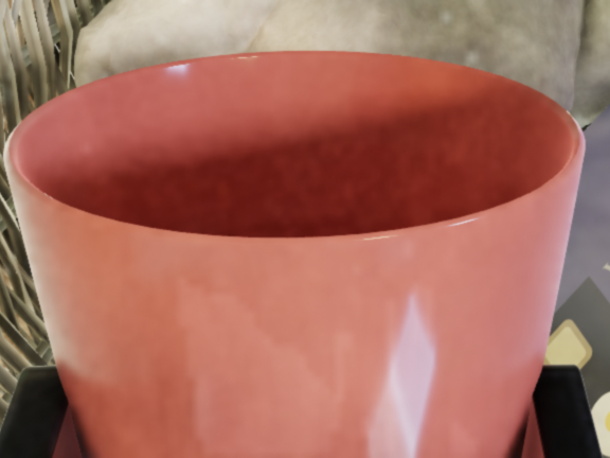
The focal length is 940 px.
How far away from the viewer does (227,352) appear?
9.3 centimetres

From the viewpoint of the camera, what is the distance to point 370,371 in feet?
0.31

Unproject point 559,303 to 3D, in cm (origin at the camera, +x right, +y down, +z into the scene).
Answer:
(6.4, 1.9, 23.5)

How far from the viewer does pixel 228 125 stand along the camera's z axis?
15.1 cm

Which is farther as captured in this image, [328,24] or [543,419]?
[328,24]

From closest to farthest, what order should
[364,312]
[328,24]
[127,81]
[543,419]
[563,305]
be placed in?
[364,312], [543,419], [127,81], [328,24], [563,305]

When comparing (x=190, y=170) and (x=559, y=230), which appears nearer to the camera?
(x=559, y=230)

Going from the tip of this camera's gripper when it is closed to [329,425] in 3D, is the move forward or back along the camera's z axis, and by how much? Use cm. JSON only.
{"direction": "back", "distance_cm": 3.4}

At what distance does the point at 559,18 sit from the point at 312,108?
99 mm

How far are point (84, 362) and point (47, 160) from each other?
0.106 ft

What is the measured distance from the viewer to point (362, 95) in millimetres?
150

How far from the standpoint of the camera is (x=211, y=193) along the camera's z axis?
0.15 meters

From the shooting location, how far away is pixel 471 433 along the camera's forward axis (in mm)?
106

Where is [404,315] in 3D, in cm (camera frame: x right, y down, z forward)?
(1.0, 0.9, 9.2)

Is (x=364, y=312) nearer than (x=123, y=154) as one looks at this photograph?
Yes

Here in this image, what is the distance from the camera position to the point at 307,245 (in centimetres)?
8.7

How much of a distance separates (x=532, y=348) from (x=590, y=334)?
0.12 meters

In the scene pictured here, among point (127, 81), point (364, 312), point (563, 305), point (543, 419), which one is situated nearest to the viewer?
point (364, 312)

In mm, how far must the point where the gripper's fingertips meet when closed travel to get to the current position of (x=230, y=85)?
49

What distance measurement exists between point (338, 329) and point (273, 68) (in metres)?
0.07

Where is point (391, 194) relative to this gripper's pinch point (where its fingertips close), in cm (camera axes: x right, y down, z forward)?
(1.4, -2.8, 2.2)

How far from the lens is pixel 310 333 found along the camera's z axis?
9.1cm

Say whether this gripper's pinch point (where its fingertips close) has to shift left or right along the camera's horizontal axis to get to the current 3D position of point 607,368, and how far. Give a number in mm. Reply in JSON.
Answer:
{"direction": "right", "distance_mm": 70}

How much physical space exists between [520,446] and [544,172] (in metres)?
0.04

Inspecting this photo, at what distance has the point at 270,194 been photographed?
0.514 feet

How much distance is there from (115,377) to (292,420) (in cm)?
2.0

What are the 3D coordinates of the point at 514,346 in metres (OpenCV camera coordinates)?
(0.023, 0.013, 0.104)
